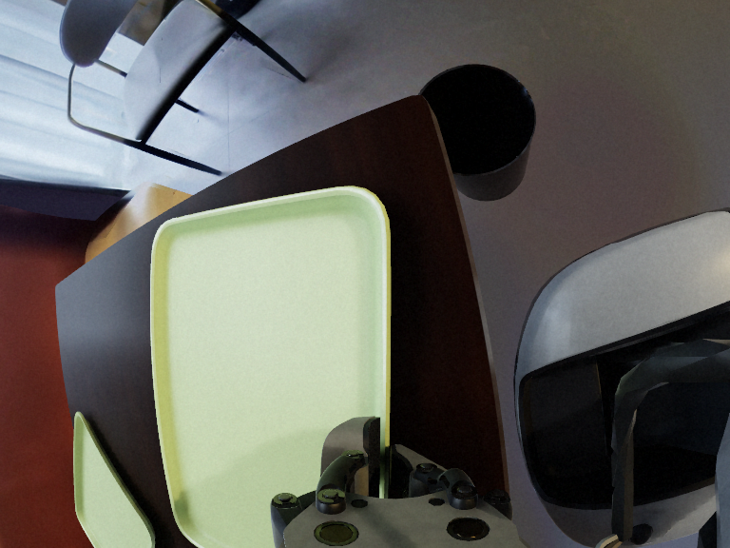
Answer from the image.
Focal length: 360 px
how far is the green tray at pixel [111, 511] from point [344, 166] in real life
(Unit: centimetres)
The vector from point [344, 166] to the green tray at pixel [111, 511] has a length of 54 cm.
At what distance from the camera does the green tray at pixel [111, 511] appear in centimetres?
In this image, the depth of the green tray at pixel [111, 511] is roughly 34 cm.
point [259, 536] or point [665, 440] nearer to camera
Comparing how far point [259, 536] and point [665, 440] are from the camera, the nearer is point [259, 536].
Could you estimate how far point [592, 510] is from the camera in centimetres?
Point [592, 510] is at a depth of 45 cm.
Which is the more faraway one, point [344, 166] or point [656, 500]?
Comparing point [344, 166] with point [656, 500], the object at greater depth is point [656, 500].
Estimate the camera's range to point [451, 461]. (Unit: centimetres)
The camera sees point [451, 461] at a depth of 18 cm.
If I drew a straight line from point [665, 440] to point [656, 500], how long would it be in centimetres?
Between point [665, 440] and point [656, 500], the distance is 11 cm.
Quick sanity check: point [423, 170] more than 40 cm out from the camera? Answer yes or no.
No.
